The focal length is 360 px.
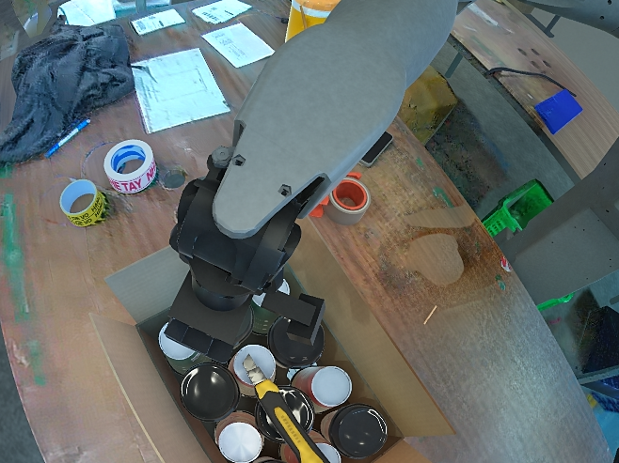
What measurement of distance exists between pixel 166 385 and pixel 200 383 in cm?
5.0

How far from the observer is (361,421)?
1.456 feet

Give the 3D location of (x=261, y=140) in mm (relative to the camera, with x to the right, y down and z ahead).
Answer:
(-26, -51, 194)

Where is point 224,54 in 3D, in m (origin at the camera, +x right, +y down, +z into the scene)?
(-0.251, -0.514, 0.945)

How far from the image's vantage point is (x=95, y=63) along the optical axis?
765mm

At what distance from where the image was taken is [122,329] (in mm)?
403

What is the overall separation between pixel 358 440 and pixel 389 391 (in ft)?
0.277

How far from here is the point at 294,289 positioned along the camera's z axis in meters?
0.560

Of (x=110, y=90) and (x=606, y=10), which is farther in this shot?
(x=110, y=90)

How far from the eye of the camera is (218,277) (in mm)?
264

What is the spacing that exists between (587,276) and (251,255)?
838mm

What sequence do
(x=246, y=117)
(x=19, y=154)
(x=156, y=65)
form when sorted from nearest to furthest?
(x=246, y=117) < (x=19, y=154) < (x=156, y=65)

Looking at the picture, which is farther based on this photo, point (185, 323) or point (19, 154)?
point (19, 154)

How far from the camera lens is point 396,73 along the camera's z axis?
0.234m

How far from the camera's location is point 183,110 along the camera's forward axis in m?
0.819

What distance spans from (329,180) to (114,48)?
95.9cm

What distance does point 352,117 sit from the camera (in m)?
0.211

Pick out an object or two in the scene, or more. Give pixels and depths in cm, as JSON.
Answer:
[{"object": "blue rectangular block", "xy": [565, 103], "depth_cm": 131.7}, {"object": "white paper sheet", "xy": [175, 78], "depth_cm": 86.7}, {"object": "dark gray cloth", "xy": [54, 101], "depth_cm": 71.1}]
